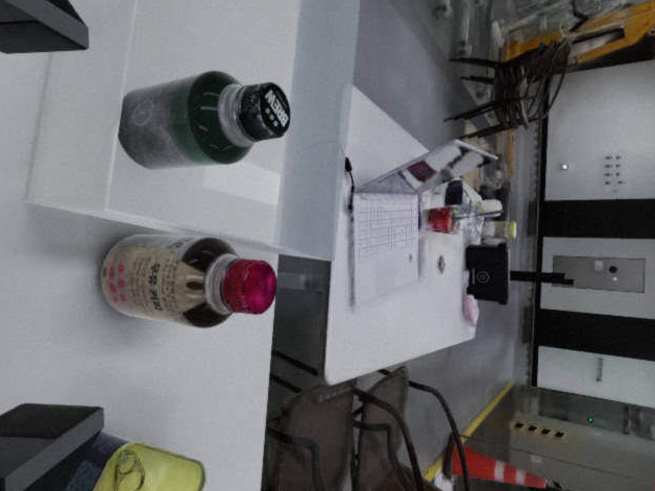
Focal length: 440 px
- range delta the chair seen at column 321, row 417 minus the laptop seen at column 394, row 200 (cm): 31
- the dark bottle seen at column 177, row 126 distance from lens (cm): 30
- Distance (point column 39, row 107, the dark bottle seen at column 177, row 126) (cm): 9
- lens-to-point column 86, row 383 distance (cm): 33
- farther of point column 306, row 298 and point column 61, row 451: point column 306, row 298
- est. distance the chair seen at column 321, row 417 to point column 155, row 149 (cm): 121
